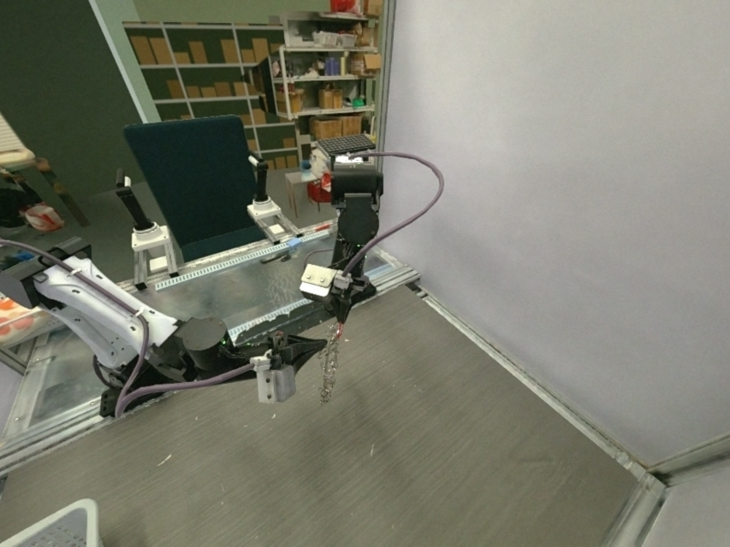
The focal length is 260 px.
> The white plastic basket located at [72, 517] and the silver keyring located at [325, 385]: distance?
approximately 44.9 centimetres
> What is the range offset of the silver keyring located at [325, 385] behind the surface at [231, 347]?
approximately 12.7 centimetres
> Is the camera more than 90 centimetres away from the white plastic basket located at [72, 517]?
no
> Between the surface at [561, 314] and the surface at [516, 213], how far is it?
approximately 27.1 centimetres
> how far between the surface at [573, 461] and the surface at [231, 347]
approximately 73.0 centimetres
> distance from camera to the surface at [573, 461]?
approximately 58.6 centimetres
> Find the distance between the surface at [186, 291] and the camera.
approximately 90.0 centimetres
